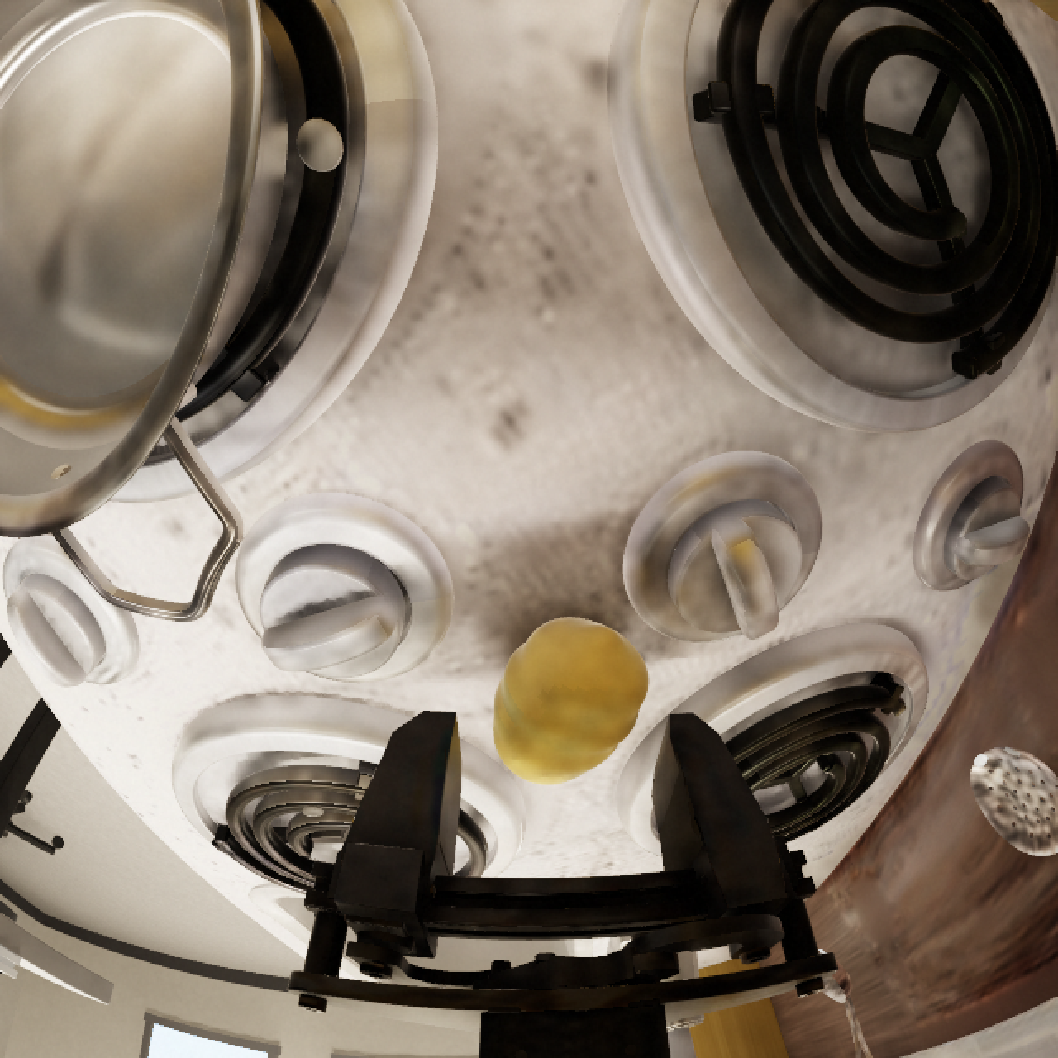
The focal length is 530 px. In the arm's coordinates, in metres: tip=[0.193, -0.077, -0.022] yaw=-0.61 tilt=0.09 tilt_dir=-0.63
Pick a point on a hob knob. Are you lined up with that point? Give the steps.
Hob knob: pixel (992, 528)
Spot straight below the gripper: (546, 674)
Error right in the image ≈ 0.137 m
Error up in the image ≈ 0.045 m
Image right, in the arm's axes = (cos(yaw), sin(yaw)) = (cos(-0.61), sin(-0.61)) = (0.820, -0.573)
Image up, in the arm's axes = (-sin(yaw), cos(yaw)) = (0.573, 0.820)
Move = error right * image right + error up * image up = 0.137 * (0.820, -0.573) + 0.045 * (0.573, 0.820) = (0.138, -0.042) m
Goal = tip + move = (0.193, -0.077) + (0.138, -0.042) = (0.331, -0.119) m
Distance to move = sqrt(0.138^2 + (-0.042)^2) = 0.144 m
Lined up (within 0.02 m)? 0.144 >= 0.02, so no
